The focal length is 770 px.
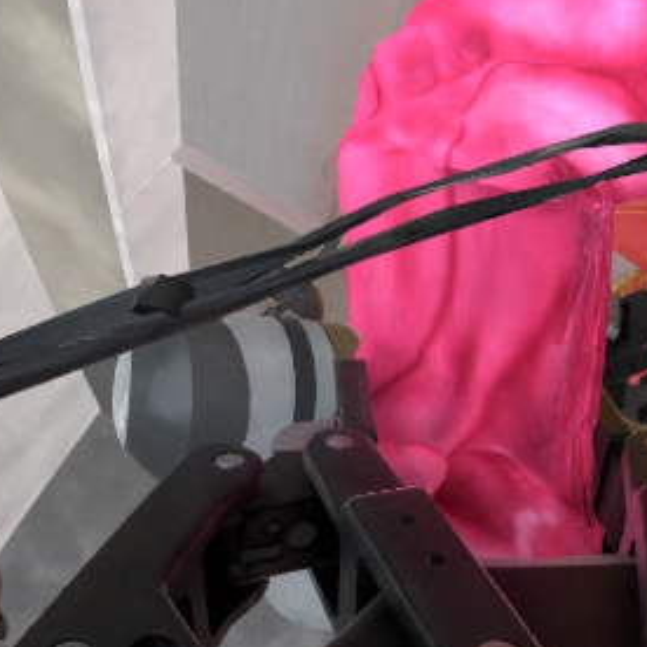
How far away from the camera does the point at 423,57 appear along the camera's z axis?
0.154 meters

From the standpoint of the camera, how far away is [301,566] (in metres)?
0.125

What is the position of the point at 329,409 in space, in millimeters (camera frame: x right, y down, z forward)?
(3, 46, 412)

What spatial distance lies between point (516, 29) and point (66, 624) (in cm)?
12.7

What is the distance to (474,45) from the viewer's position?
15.0 centimetres

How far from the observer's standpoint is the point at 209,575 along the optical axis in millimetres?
124

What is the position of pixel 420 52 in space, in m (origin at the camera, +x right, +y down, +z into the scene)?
(0.020, -0.057, 0.153)

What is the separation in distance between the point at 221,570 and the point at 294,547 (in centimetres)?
1.3

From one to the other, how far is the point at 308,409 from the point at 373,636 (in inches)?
12.54

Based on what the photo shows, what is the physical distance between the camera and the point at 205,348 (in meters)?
0.388

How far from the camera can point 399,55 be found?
0.153 meters

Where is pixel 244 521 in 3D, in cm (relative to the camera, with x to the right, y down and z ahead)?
(-1.2, 3.1, 11.8)

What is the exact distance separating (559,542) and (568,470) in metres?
0.021

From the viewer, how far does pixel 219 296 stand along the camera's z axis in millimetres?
78

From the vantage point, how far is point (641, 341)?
0.832 feet

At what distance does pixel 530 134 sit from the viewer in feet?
0.386
